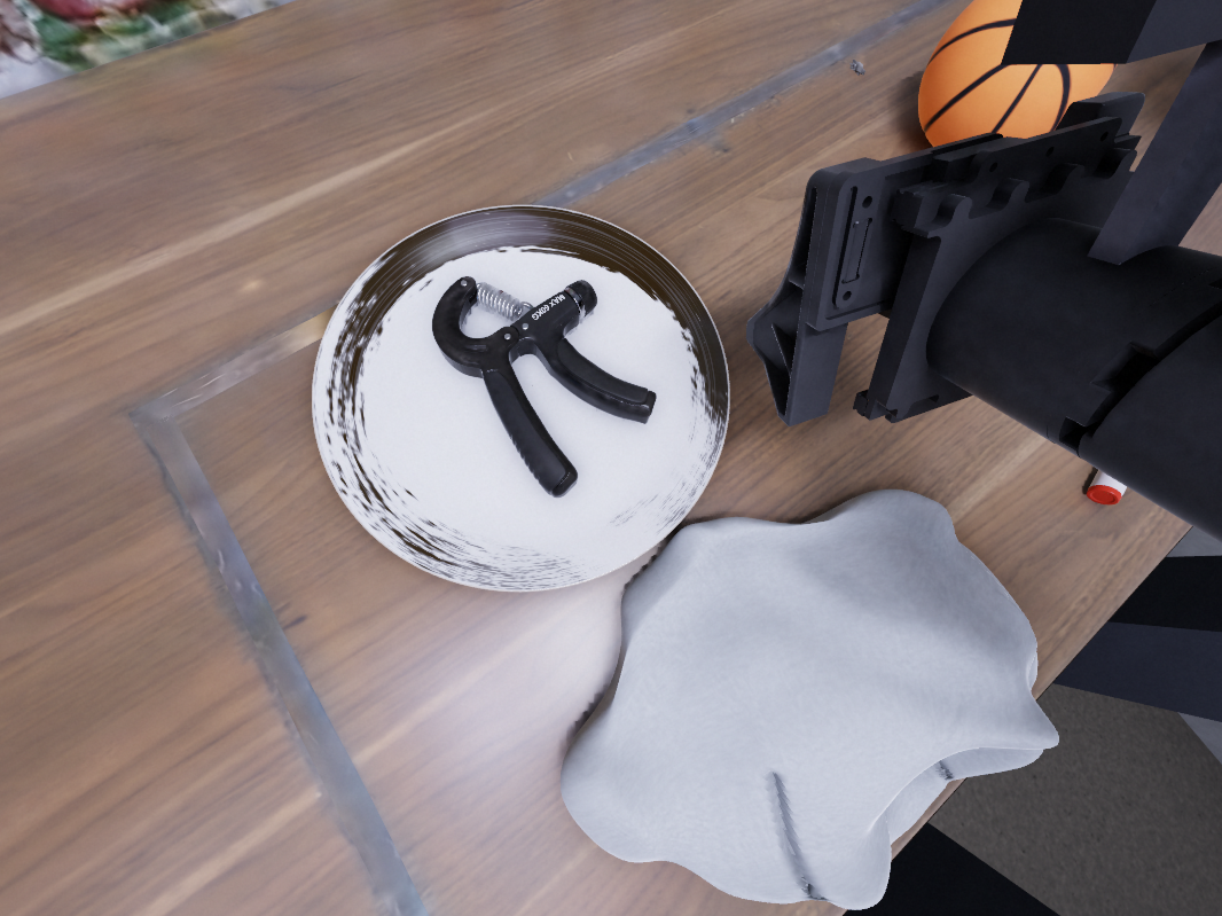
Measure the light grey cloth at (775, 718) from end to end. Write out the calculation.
Physical span ~ 24.9 cm
Edge pixels: (619, 857), (968, 549)
Span in pixels = sqrt((968 - 619)**2 + (857 - 549)**2) = 465 px
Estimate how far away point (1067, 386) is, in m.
0.122
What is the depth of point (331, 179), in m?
0.324
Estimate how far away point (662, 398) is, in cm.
30.0
